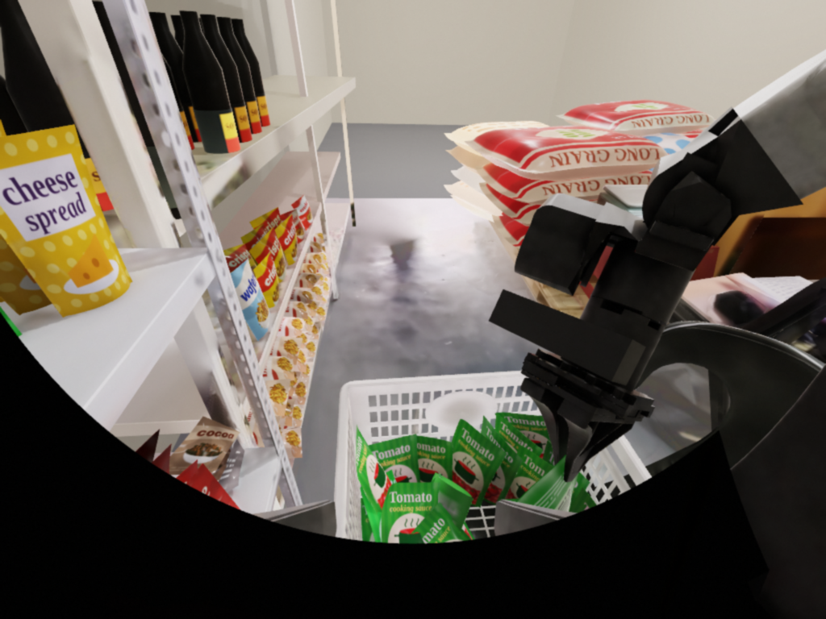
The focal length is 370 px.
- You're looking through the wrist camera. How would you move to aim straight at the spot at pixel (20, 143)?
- left 31.3 centimetres / up 13.0 centimetres
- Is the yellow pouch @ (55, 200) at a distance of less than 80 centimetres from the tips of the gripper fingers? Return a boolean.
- true
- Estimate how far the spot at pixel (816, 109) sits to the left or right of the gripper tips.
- right 19.7 centimetres
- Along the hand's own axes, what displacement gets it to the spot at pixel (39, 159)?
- left 31.3 centimetres / up 11.9 centimetres / forward 24.2 centimetres
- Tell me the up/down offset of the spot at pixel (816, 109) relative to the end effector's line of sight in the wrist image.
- up 13.4 centimetres
